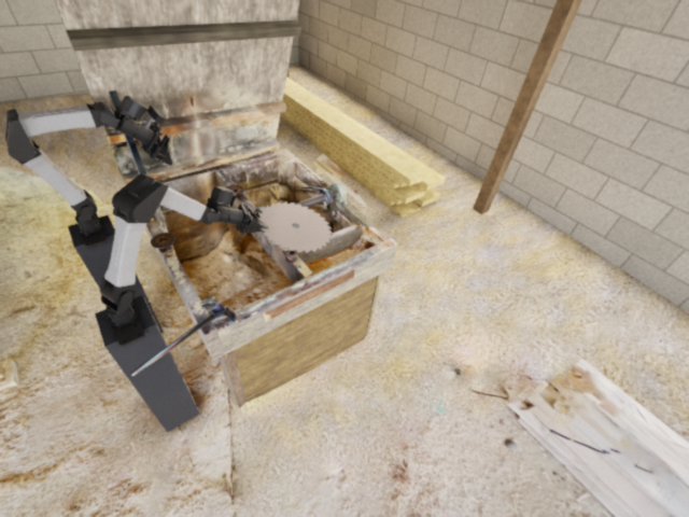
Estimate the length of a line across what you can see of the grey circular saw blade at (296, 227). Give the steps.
True span ≈ 29.9 cm
Edges: (258, 217), (331, 237)
Span in the image = √((331 - 258)² + (237 - 217)²) = 76 px
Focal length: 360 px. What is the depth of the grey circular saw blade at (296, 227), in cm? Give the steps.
Depth = focal length × true span / span in the image = 360 × 29.9 / 76 = 141.6 cm
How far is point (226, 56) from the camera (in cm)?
136.4
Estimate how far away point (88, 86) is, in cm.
119.3
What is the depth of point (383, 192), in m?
2.801
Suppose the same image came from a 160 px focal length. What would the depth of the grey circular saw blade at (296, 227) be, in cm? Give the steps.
Depth = focal length × true span / span in the image = 160 × 29.9 / 76 = 62.9 cm
